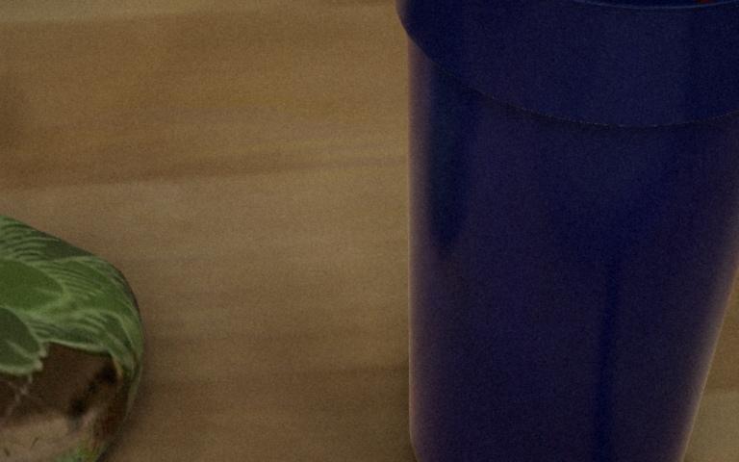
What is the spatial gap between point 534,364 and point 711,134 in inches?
2.68

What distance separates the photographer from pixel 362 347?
22.94 inches

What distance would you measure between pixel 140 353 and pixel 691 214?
143 millimetres

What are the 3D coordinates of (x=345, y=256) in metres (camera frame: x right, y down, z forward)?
(-0.006, 0.007, 0.610)

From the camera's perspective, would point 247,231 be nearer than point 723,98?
No

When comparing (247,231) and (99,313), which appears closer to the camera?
(99,313)

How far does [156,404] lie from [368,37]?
16.7cm

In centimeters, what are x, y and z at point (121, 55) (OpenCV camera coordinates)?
(-7.0, -5.0, 67.7)

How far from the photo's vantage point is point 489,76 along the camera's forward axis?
45.2 cm

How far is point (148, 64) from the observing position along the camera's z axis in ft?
2.210

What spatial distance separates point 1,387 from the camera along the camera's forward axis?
518 mm

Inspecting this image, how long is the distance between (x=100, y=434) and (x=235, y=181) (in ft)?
0.398

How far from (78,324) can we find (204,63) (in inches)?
6.08

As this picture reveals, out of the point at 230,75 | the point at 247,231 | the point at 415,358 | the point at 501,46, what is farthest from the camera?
the point at 230,75

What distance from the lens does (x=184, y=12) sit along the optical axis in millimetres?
695

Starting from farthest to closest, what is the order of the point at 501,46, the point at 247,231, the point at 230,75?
1. the point at 230,75
2. the point at 247,231
3. the point at 501,46

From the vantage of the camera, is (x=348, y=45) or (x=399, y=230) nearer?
(x=399, y=230)

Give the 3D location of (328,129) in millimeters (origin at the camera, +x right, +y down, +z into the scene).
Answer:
(-11, -28, 653)

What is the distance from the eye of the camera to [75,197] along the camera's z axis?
0.624 m

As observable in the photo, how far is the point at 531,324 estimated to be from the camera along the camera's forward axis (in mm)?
491

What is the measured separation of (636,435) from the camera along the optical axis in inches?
20.31

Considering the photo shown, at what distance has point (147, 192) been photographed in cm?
62.7

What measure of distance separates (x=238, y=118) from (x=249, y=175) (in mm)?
26
